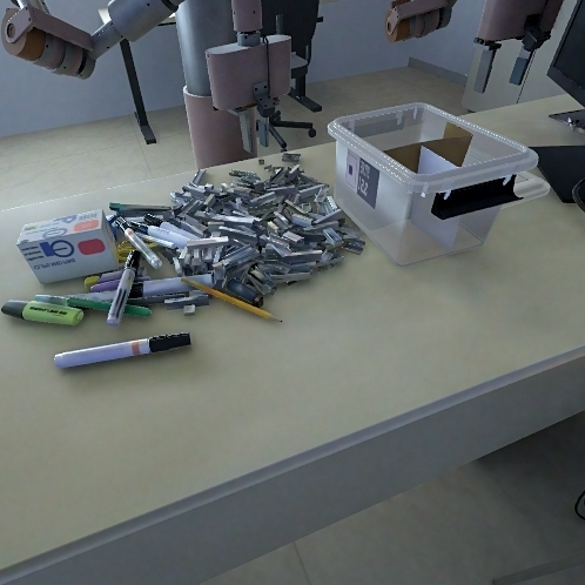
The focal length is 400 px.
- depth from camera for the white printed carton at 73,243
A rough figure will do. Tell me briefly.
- 50 cm from the camera.
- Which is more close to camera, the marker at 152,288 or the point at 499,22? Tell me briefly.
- The marker at 152,288 sits closer.
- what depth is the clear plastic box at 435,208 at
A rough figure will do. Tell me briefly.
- Maybe 48 cm.
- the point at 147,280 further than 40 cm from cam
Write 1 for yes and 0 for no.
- 1
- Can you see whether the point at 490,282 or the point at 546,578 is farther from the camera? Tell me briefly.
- It's the point at 546,578.
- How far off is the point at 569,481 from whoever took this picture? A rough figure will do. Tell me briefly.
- I'd say 110 cm.
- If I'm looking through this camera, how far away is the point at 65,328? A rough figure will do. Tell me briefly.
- 47 cm.
